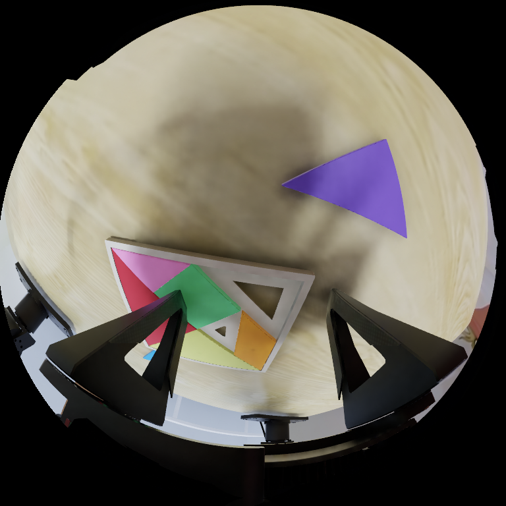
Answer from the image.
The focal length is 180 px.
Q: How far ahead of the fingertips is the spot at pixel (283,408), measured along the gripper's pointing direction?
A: 0.4in.
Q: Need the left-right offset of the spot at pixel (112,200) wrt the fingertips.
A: Left: 3.3in.
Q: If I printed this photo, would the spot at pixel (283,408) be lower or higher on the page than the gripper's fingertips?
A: Lower.
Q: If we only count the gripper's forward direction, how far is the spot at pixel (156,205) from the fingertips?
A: 0.2in.
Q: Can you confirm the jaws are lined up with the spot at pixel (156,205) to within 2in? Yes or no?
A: No.
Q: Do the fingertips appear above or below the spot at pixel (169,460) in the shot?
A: Above.
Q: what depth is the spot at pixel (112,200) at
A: 3.0in.
